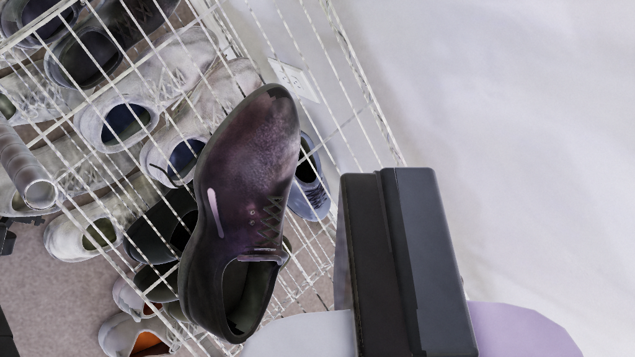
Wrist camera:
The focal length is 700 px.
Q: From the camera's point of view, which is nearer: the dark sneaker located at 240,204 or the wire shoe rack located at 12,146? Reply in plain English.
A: The wire shoe rack sits closer.
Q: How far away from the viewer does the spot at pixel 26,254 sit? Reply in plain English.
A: I'd estimate 1366 millimetres.
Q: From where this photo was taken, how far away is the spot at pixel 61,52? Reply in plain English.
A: The spot at pixel 61,52 sits about 1059 millimetres away.
